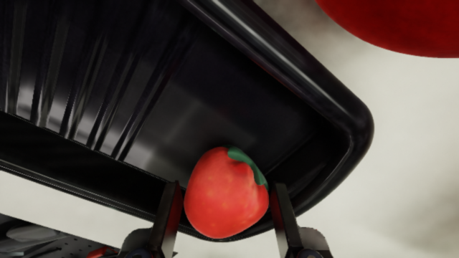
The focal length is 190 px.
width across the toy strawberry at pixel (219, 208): 1.9 in
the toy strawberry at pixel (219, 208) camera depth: 3.9 in
